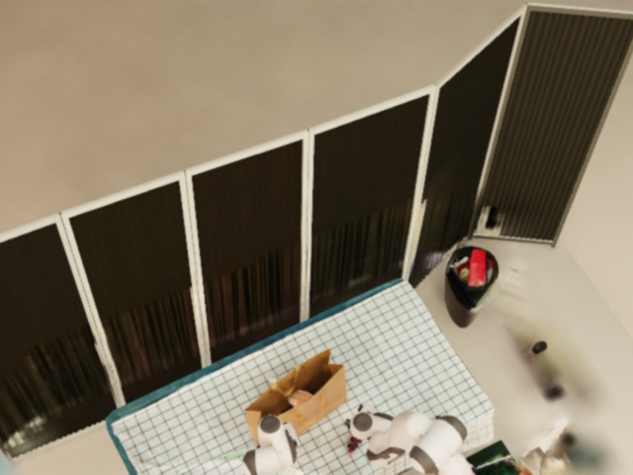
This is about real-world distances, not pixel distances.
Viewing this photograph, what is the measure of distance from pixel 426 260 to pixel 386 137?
1.341m

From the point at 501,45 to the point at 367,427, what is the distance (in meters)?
1.573

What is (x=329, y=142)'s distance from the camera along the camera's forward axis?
361.5 centimetres

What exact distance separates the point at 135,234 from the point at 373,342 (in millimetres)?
1183

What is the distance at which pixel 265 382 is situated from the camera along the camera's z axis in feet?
13.420

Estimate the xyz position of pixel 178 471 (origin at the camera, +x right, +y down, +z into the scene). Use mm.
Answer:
(-540, 916, 3888)

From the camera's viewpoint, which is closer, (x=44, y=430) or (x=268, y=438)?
(x=268, y=438)

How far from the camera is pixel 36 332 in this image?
3.814 m

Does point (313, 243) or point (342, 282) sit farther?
point (342, 282)

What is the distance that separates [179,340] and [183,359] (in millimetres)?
190

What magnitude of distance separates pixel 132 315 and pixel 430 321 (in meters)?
1.258

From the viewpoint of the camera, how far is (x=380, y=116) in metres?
3.609

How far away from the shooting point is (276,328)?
467.5 centimetres

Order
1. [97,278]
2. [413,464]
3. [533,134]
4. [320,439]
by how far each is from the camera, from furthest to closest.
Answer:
[533,134] → [320,439] → [97,278] → [413,464]

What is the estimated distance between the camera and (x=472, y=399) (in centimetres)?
406.3

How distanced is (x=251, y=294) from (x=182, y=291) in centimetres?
38.0

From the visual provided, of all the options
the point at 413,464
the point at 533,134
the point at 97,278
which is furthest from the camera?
the point at 533,134

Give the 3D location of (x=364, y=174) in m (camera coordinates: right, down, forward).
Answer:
(0.188, -0.246, 3.888)

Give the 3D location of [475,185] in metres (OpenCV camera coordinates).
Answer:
(0.770, -0.252, 4.803)

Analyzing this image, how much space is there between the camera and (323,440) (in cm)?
396.1

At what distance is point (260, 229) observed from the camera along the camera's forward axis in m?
3.891

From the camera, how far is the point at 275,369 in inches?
162.26

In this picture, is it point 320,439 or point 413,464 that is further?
point 320,439
